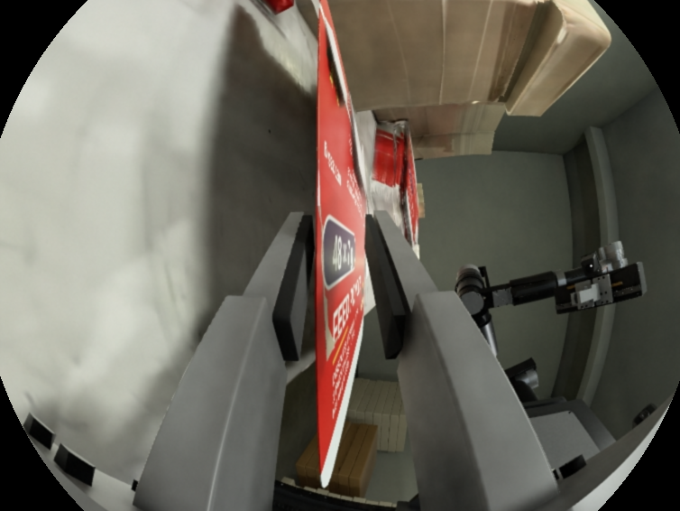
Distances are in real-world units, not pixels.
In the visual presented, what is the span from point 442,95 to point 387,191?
0.640 ft

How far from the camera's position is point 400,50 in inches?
8.29

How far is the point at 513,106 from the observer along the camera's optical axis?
0.267m

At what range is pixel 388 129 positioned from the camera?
52.3 cm

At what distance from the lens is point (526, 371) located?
52.4 cm

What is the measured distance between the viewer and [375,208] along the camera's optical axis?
45.0cm

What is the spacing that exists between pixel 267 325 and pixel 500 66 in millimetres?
382

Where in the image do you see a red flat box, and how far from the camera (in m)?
(337,189), 0.086 m

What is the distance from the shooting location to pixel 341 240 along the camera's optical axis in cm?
9.6

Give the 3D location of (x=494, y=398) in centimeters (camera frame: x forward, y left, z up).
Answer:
(1.9, -1.6, -1.5)

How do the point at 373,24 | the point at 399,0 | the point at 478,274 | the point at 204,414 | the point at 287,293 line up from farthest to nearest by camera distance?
the point at 478,274
the point at 373,24
the point at 399,0
the point at 287,293
the point at 204,414

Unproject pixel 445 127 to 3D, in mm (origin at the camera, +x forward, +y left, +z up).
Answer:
(573, -287, 347)

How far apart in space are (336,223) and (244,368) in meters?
0.066

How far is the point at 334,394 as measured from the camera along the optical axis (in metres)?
0.084

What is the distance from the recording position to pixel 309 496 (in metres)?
0.403

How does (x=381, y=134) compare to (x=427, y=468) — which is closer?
(x=427, y=468)

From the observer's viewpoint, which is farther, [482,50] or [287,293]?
[482,50]

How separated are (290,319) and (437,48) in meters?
0.317
